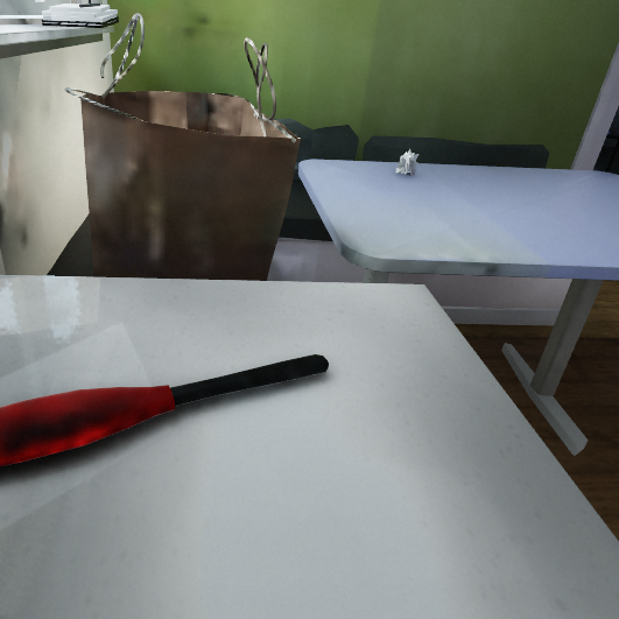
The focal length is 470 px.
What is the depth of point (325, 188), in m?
1.286
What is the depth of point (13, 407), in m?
0.266
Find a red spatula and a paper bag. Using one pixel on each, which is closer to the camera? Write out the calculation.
Red spatula: at (0, 436), depth ≈ 24.8 cm
Paper bag: at (212, 211), depth ≈ 51.7 cm
Compare the depths: 24.8 < 51.7
Answer: red spatula
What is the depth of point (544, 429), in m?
1.564
